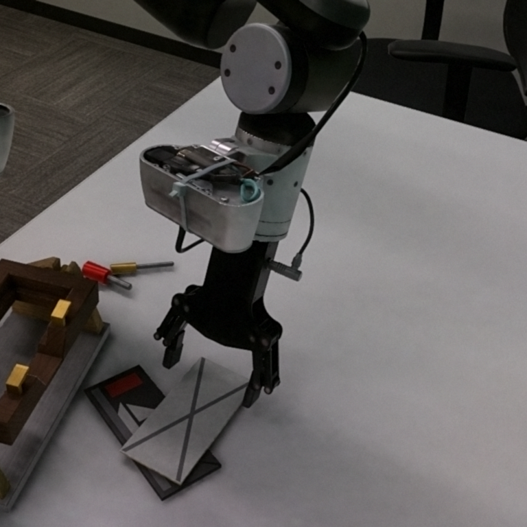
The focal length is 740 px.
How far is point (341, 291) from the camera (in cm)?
75.6
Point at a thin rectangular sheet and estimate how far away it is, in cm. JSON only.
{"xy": [213, 397], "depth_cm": 63.1}
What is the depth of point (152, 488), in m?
0.564
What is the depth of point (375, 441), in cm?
61.2
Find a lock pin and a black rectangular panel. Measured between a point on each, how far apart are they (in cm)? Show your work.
Lock pin: pixel (90, 271), depth ≈ 73.5 cm
Black rectangular panel: pixel (129, 409), depth ≈ 61.7 cm
Offset across the image ≈ 12.5 cm
Depth offset = 73.5 - 61.7 = 11.8 cm
Distance = sqrt(offset across the image^2 + depth offset^2) = sqrt(12.5^2 + 11.8^2) = 17.2 cm
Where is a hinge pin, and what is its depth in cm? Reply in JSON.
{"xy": [120, 269], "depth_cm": 74.9}
